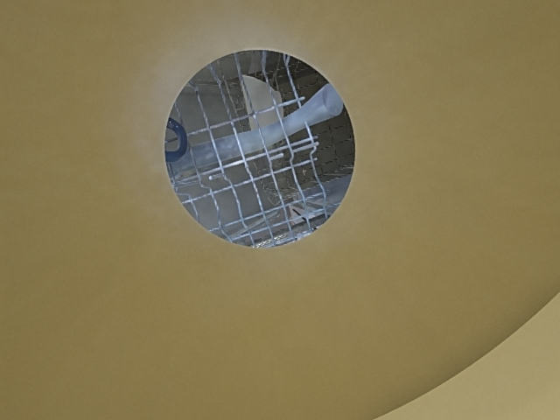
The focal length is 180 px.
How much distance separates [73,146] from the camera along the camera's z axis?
0.109 feet

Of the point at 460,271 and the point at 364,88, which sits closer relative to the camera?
the point at 460,271

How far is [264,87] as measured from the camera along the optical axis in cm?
40.5

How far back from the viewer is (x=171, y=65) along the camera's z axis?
0.185ft

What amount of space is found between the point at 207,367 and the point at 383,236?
6.3cm

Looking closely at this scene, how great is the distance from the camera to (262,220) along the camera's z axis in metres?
0.575

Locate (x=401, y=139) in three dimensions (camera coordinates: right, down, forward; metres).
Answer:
(0.040, -0.023, 0.061)

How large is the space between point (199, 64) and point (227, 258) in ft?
0.277

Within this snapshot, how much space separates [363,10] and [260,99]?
40.9 cm

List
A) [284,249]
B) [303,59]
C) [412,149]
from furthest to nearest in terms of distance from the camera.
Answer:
[284,249] > [303,59] > [412,149]

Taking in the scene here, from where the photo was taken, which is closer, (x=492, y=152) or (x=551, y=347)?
(x=551, y=347)

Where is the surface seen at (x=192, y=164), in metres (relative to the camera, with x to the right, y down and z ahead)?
(-0.132, -0.068, 0.275)

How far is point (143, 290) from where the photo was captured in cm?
4.2

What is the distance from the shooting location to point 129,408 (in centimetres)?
2.7

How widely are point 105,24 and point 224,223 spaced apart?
50.7cm

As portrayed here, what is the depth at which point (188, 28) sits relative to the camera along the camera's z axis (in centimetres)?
4.6

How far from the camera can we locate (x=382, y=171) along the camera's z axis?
0.075m
